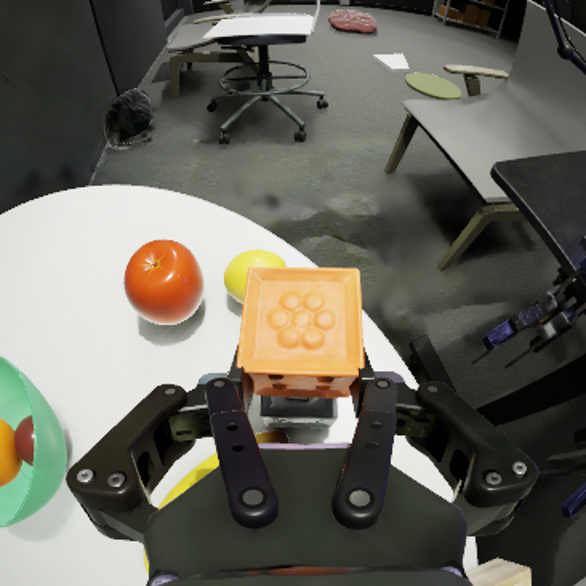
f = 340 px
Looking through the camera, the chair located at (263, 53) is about 142 cm away.
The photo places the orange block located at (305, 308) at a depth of 15 cm.
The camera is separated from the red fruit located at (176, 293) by 26 cm.
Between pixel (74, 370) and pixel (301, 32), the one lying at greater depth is pixel (301, 32).
